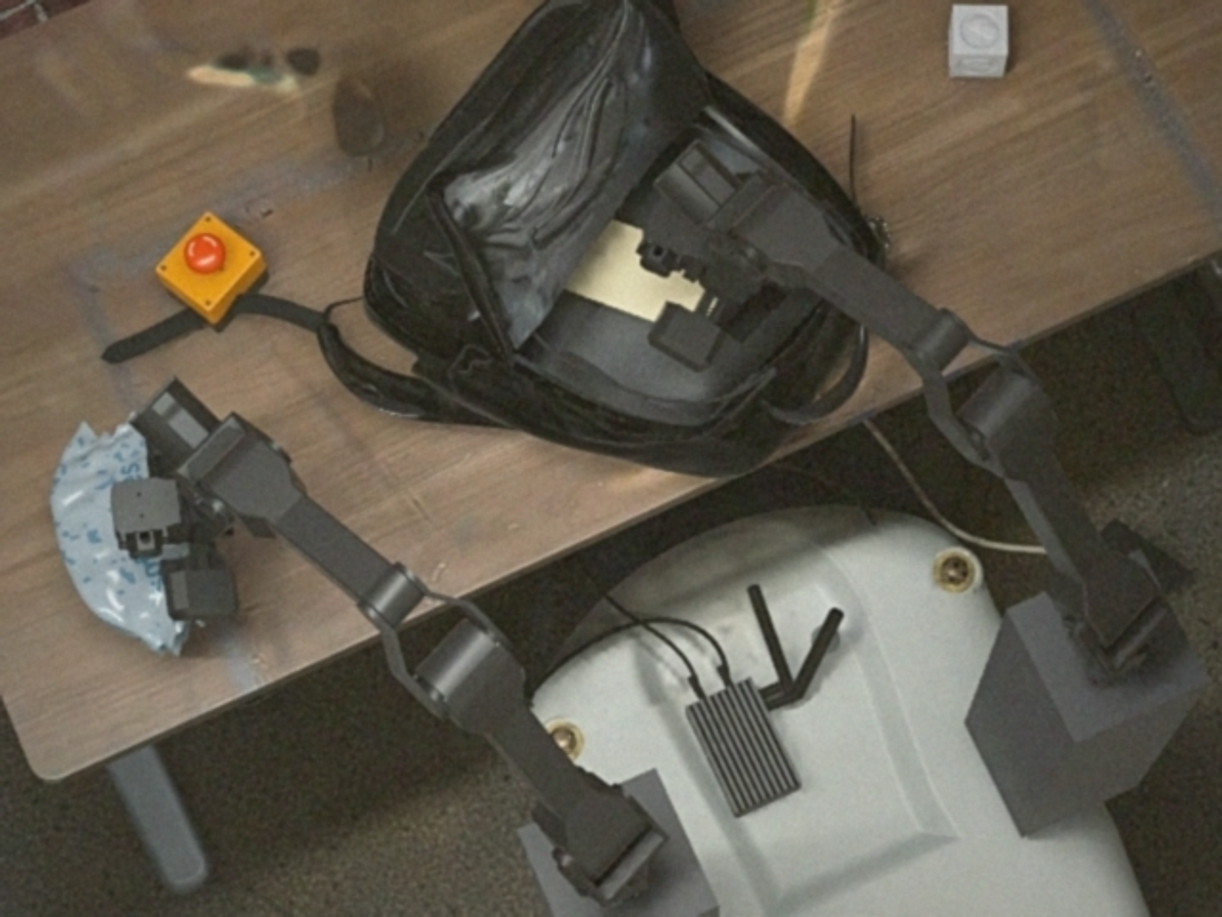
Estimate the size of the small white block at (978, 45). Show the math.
Real size ≈ 6.9 cm
Endpoints: (978, 6), (978, 75)
Apparent size = 75 - 6 = 69 px
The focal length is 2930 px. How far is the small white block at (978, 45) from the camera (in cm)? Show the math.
Distance from the camera = focal length · real size / apparent size = 2930 · 6.9 / 69 = 293.0 cm
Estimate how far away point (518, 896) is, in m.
3.52
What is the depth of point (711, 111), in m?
2.76
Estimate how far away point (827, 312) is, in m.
2.70
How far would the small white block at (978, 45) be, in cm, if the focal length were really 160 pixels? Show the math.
Distance from the camera = focal length · real size / apparent size = 160 · 6.9 / 69 = 16.0 cm
